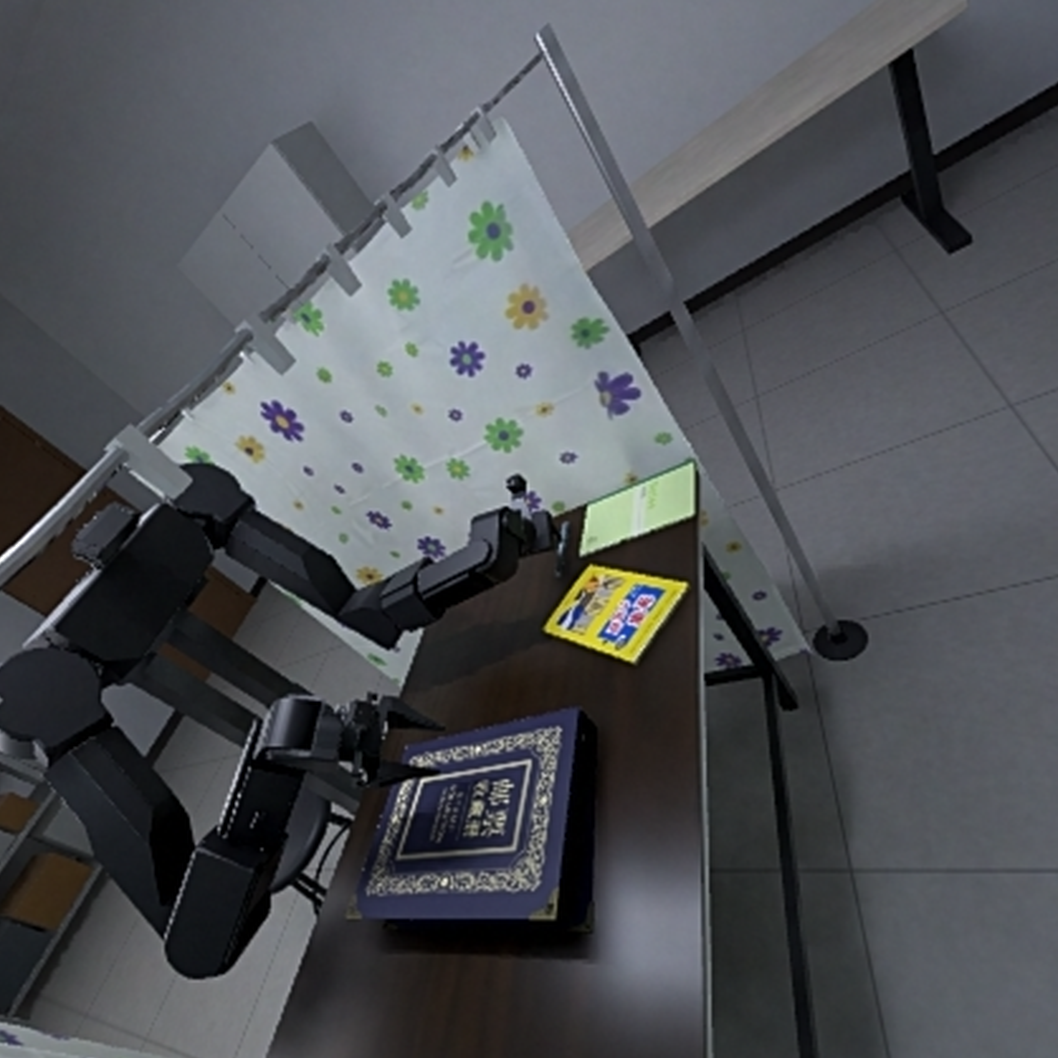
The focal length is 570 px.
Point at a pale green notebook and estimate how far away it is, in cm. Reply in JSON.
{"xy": [626, 517], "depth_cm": 102.8}
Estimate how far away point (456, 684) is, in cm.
103.9
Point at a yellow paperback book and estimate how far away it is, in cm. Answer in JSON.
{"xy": [628, 611], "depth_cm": 86.5}
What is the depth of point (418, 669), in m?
1.15
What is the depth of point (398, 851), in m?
0.77
